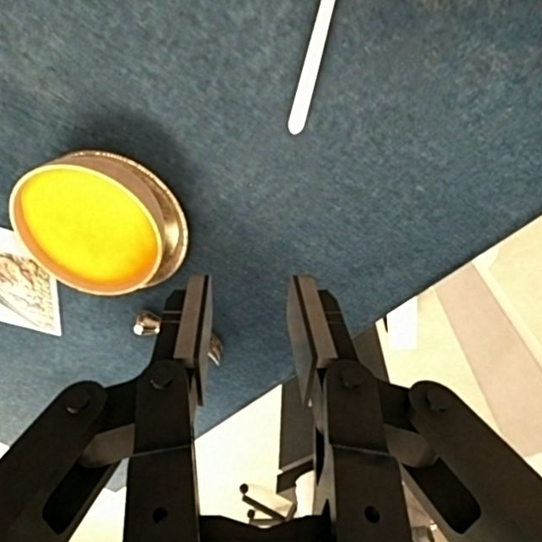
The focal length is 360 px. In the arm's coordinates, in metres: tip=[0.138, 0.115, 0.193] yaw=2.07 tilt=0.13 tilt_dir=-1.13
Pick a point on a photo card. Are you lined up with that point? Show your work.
Photo card: pixel (22, 291)
Spot straight below the gripper: (275, 138)
Gap right in the image: about -0.268 m
Gap up in the image: about -0.181 m
Image right, in the arm's axes = (cos(yaw), sin(yaw)) = (cos(2.07), sin(2.07)) = (-0.479, 0.878)
Image up, in the arm's axes = (-sin(yaw), cos(yaw)) = (-0.878, -0.479)
Move = gap right * image right + gap up * image up = -0.268 * (-0.479, 0.878) + (-0.181) * (-0.878, -0.479) = (0.287, -0.149) m
New position = tip + move = (0.138, 0.115) + (0.287, -0.149) = (0.425, -0.034) m
Length of the move = sqrt(0.287^2 + (-0.149)^2) = 0.323 m
Lined up (within 0.02 m)? 0.323 >= 0.02, so no
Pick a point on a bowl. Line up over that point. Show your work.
Bowl: pixel (101, 245)
Spot straight below the gripper: (275, 138)
Gap right in the image: about -0.134 m
Gap up in the image: about -0.078 m
Image right, in the arm's axes = (cos(yaw), sin(yaw)) = (cos(2.07), sin(2.07)) = (-0.479, 0.878)
Image up, in the arm's axes = (-sin(yaw), cos(yaw)) = (-0.878, -0.479)
Move = gap right * image right + gap up * image up = -0.134 * (-0.479, 0.878) + (-0.078) * (-0.878, -0.479) = (0.133, -0.080) m
New position = tip + move = (0.138, 0.115) + (0.133, -0.080) = (0.271, 0.035) m
Length of the move = sqrt(0.133^2 + (-0.080)^2) = 0.155 m
Already lined up (within 0.02 m)? 0.155 >= 0.02, so no
